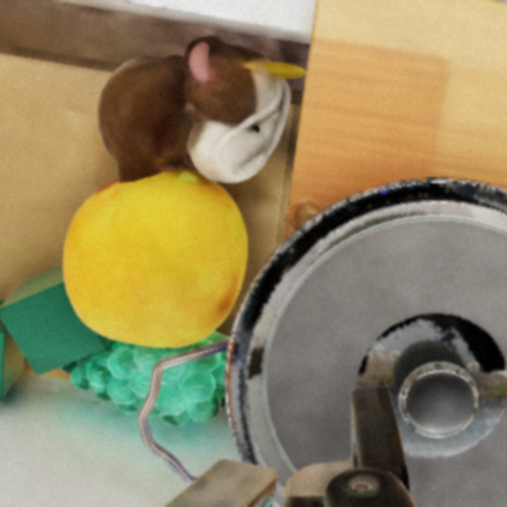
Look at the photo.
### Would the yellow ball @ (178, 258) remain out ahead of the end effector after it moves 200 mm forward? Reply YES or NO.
NO

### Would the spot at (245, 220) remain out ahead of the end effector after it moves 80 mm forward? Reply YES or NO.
YES

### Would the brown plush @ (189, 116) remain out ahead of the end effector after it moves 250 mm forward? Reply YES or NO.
NO

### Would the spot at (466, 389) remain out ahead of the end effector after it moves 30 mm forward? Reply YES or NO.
NO

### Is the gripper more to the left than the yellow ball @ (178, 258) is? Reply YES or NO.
NO

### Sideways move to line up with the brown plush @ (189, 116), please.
Something like 3 in to the left.

